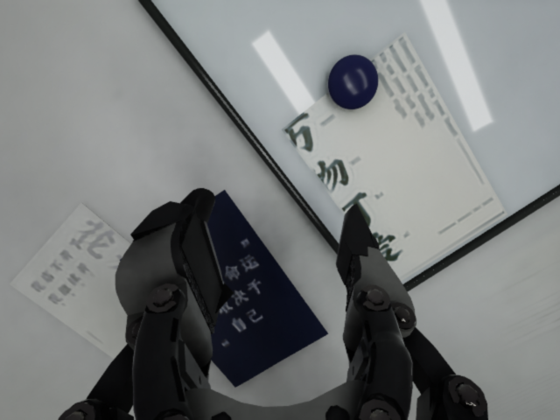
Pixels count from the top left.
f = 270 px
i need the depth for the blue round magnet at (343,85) 6.2 in.
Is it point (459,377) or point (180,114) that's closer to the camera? Point (459,377).
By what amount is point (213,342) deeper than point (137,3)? 2.2 in.
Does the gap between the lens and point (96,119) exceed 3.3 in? Yes.
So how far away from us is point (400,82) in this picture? 6.5 in.
